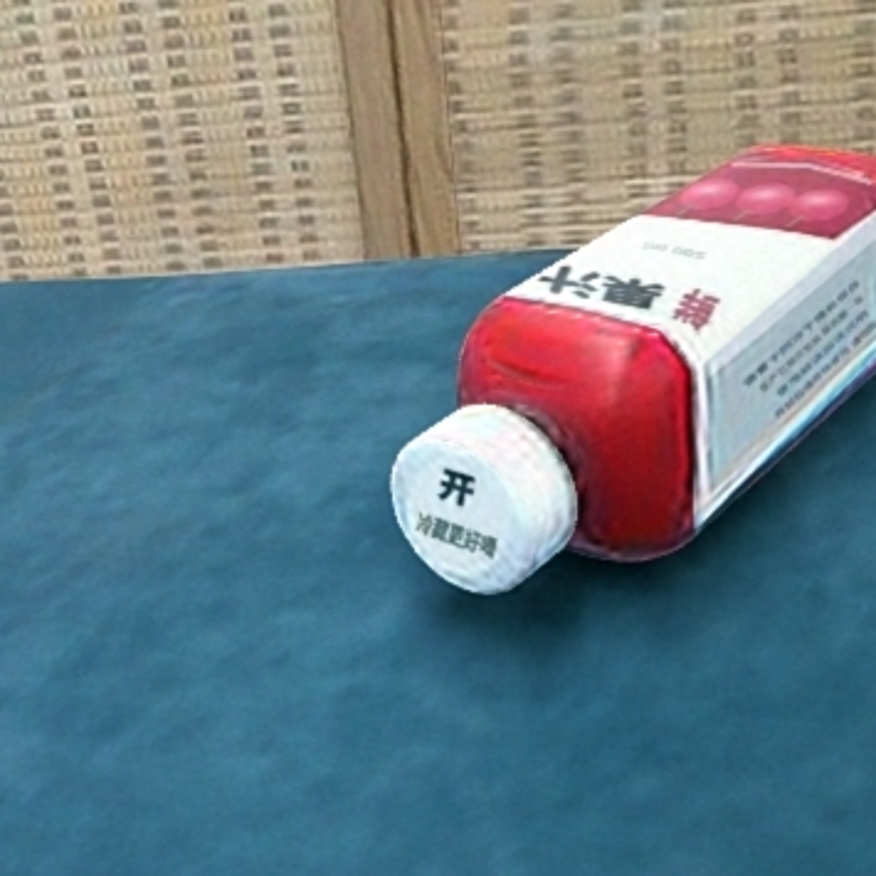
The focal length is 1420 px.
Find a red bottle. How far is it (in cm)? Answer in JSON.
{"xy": [780, 299], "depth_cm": 34.7}
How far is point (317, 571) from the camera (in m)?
0.36
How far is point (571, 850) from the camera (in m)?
0.27
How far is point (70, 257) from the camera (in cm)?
95.2
